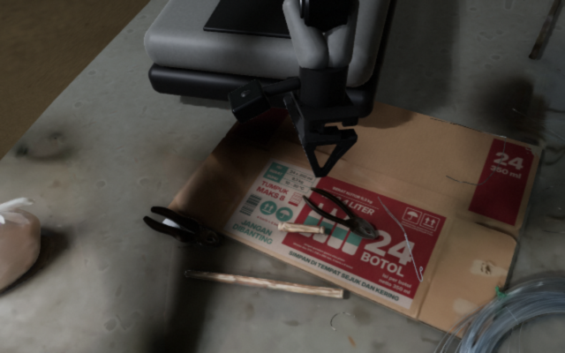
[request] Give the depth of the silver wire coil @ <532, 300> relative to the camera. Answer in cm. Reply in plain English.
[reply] The silver wire coil @ <532, 300> sits 71.6 cm from the camera.
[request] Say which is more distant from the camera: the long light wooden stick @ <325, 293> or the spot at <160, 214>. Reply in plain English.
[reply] Measured from the camera, the farther of the long light wooden stick @ <325, 293> and the spot at <160, 214> is the spot at <160, 214>.
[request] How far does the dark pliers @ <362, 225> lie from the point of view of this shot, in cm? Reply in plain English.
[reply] The image puts the dark pliers @ <362, 225> at a depth of 82.4 cm.
